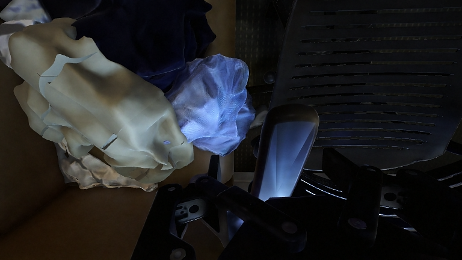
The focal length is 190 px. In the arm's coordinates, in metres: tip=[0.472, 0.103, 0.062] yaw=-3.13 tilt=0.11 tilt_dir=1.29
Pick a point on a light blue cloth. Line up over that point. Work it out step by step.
Light blue cloth: at (194, 90)
Where the gripper would land: (266, 149)
Gap right in the image: about -0.113 m
Gap up in the image: about 0.018 m
Image right, in the arm's axes = (cos(yaw), sin(yaw)) = (cos(-3.13), sin(-3.13)) = (-1.000, -0.012)
Image up, in the arm's axes = (-sin(yaw), cos(yaw)) = (0.012, -1.000)
Move = gap right * image right + gap up * image up = -0.113 * (-1.000, -0.012) + 0.018 * (0.012, -1.000) = (0.113, -0.017) m
Target = tip + move = (0.472, 0.103) + (0.113, -0.017) = (0.585, 0.086) m
Length of the move = sqrt(0.113^2 + (-0.017)^2) = 0.114 m
Lined up before moving (within 0.02 m)? 0.114 >= 0.02, so no
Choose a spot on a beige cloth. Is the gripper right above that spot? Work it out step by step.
Beige cloth: at (88, 89)
Where the gripper would land: (266, 149)
Gap right in the image: about -0.222 m
Gap up in the image: about 0.054 m
Image right, in the arm's axes = (cos(yaw), sin(yaw)) = (cos(-3.13), sin(-3.13)) = (-1.000, -0.012)
Image up, in the arm's axes = (-sin(yaw), cos(yaw)) = (0.012, -1.000)
Move = gap right * image right + gap up * image up = -0.222 * (-1.000, -0.012) + 0.054 * (0.012, -1.000) = (0.223, -0.051) m
Target = tip + move = (0.472, 0.103) + (0.223, -0.051) = (0.695, 0.052) m
Length of the move = sqrt(0.223^2 + (-0.051)^2) = 0.229 m
Lined up (within 0.02 m)? 0.229 >= 0.02, so no
